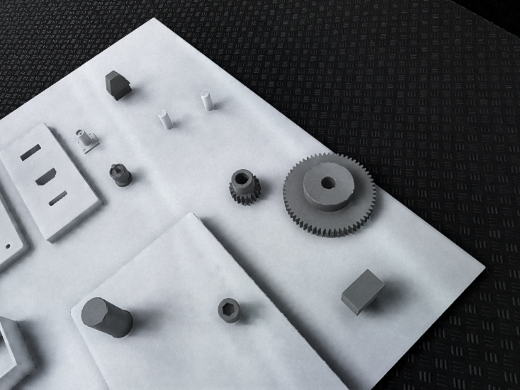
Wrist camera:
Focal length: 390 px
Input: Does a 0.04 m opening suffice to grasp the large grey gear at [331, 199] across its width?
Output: No
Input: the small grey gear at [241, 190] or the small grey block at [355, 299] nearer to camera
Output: The small grey block
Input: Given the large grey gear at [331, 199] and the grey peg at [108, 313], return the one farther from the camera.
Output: The large grey gear
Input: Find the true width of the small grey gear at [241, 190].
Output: 2.2 cm
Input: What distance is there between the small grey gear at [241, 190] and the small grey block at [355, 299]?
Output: 10.3 cm
